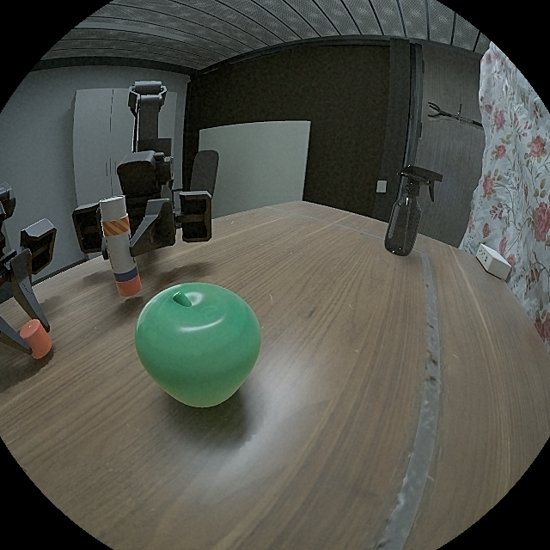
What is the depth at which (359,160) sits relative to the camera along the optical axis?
1599 mm

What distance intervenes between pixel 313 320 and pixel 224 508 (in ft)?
0.574

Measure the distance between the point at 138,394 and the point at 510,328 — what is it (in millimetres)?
468

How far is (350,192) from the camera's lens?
1750 mm

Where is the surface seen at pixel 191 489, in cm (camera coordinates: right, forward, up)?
(-4.5, 7.1, -11.4)

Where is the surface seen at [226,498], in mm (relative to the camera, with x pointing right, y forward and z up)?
(-25, 70, -117)

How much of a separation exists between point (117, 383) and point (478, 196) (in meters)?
0.964

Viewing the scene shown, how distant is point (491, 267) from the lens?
36.6 cm

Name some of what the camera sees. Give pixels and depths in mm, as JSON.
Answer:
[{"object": "white power strip box", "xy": [488, 257], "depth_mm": 383}, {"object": "dark spray bottle", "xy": [400, 227], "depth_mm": 360}, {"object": "green toy apple", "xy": [182, 321], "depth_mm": 89}, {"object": "orange glue stick cap", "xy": [36, 332], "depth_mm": 101}]

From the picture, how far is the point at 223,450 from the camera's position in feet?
0.315

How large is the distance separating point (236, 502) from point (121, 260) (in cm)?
20.4

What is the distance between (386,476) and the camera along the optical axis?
7.9cm

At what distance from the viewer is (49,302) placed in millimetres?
172

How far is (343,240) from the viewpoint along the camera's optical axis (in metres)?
0.429

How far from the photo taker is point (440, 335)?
7.52 inches

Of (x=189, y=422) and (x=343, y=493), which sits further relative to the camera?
(x=189, y=422)

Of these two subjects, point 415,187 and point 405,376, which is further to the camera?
point 415,187

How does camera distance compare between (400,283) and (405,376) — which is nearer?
(405,376)
